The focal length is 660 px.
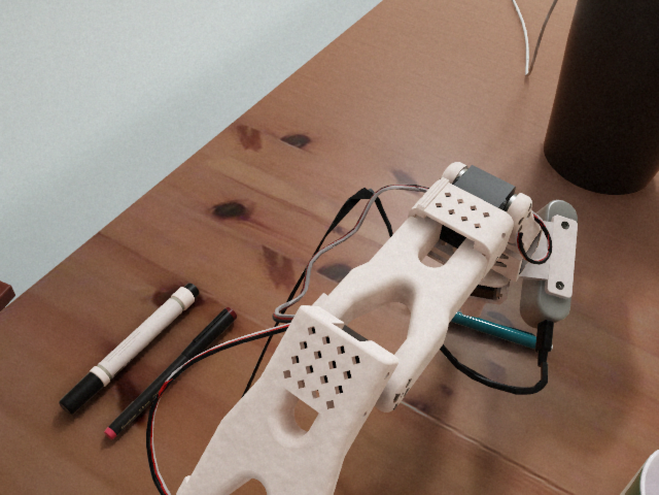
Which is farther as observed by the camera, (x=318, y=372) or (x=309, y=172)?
(x=309, y=172)

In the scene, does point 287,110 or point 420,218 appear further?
point 287,110

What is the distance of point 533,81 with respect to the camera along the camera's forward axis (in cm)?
83.2

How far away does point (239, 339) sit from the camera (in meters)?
0.348

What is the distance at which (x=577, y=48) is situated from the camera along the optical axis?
61.8 centimetres

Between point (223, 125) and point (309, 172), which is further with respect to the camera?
point (223, 125)

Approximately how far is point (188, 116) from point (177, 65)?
262mm

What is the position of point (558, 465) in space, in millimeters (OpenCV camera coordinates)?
(171, 162, 494)

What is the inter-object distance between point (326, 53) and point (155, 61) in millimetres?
1399

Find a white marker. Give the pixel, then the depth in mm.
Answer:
(183, 296), 556 mm

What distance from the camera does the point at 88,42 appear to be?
2135 mm

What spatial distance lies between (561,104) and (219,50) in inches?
65.93

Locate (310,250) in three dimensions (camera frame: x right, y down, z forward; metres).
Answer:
(-0.018, 0.002, 0.621)

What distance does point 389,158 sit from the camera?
2.350ft

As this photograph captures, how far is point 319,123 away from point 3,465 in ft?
1.516

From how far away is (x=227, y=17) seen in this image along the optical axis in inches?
90.31

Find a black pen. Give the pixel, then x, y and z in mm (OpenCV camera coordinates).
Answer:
(217, 326), at (-91, 64, 542)

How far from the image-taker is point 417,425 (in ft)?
1.670

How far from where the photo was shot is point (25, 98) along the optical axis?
6.313ft
